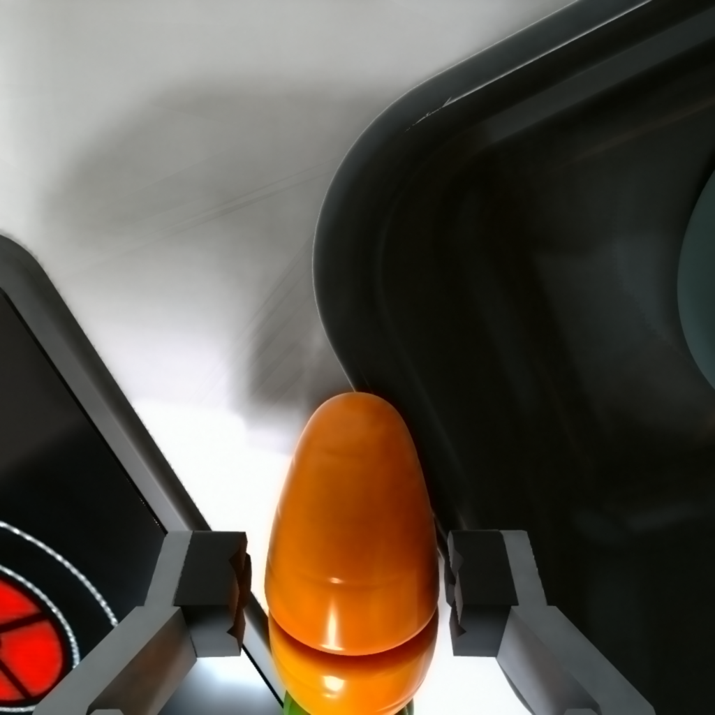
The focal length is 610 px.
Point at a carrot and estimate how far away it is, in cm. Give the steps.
Position in the image: (382, 579)
Edges: (351, 392), (351, 655)
Size in the image = 655 − 392 = 263 px
True size ≈ 4.9 cm
Depth = focal length × true size / size in the image = 610 × 4.9 / 263 = 11.4 cm
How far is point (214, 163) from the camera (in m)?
0.12
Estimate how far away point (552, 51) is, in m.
0.10
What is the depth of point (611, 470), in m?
0.20
